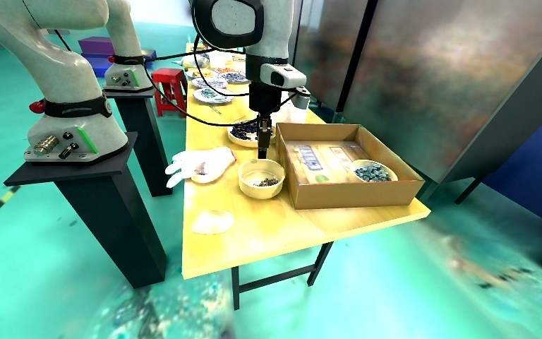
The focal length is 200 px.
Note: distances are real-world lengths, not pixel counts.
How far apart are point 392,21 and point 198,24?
1640 millimetres

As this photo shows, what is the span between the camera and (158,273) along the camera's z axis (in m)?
0.927

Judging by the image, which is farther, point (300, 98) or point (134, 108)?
point (134, 108)

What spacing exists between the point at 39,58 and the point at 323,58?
2.172 meters

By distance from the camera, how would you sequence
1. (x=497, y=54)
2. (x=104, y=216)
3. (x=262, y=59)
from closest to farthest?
(x=262, y=59) < (x=104, y=216) < (x=497, y=54)

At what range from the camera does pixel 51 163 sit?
51.3cm

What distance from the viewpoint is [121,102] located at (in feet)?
3.300

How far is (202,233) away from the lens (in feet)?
1.319

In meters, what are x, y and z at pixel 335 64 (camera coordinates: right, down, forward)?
(0.625, -1.014, 1.926)

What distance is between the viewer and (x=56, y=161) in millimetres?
509

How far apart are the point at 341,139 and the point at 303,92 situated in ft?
1.327

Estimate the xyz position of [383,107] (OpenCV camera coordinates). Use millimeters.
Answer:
(872, -478, 1542)

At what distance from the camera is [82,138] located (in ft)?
1.666

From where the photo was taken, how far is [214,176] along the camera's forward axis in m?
0.527

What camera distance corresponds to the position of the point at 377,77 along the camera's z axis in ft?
5.121

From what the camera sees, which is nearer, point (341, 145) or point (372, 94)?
point (341, 145)

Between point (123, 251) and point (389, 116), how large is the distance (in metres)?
1.788

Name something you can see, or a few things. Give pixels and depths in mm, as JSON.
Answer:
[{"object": "white glove", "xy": [221, 158], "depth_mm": 579}, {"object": "cardboard box", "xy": [329, 159], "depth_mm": 646}]
